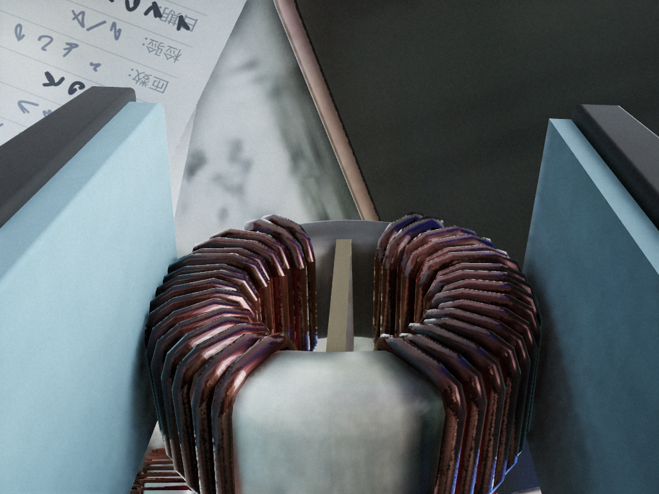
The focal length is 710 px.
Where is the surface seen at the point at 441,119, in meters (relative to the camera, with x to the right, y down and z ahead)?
(0.023, -0.026, 0.147)

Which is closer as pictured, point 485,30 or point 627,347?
point 627,347

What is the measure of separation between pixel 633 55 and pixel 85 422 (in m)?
0.128

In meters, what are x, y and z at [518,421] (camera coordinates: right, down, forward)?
(0.016, 0.015, 0.061)

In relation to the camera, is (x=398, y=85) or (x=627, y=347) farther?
(x=398, y=85)

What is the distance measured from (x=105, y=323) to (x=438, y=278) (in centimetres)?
3.0

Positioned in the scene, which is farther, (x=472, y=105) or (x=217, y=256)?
(x=472, y=105)

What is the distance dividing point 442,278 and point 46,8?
0.106 meters

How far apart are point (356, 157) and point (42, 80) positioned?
6.5 cm

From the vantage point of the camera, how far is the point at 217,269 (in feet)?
0.225

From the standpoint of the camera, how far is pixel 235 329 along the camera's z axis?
2.33 inches

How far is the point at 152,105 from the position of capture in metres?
0.065

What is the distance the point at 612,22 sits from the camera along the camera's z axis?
0.446ft

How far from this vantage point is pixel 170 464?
0.642 feet

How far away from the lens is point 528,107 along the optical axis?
146 mm

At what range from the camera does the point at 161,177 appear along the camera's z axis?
6.7cm

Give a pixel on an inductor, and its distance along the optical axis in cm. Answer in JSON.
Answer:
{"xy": [259, 347], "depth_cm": 5.7}

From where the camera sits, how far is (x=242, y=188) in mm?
165
